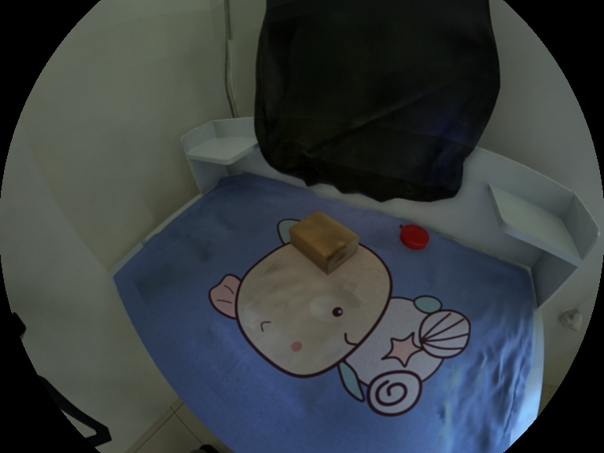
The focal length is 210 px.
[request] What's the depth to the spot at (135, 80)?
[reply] That's 11.1 inches.
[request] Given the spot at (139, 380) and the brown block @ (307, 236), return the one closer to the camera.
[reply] the brown block @ (307, 236)
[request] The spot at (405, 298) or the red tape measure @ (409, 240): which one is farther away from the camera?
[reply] The red tape measure @ (409, 240), by depth.
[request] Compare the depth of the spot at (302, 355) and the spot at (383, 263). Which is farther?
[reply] The spot at (383, 263), I'd say.
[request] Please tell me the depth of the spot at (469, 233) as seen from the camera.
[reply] Somewhere near 10.9 inches.
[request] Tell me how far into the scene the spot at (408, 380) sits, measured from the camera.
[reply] It's about 6.5 inches away.
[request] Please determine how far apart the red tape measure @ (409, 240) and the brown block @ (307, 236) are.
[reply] About 6.3 inches, straight-line.
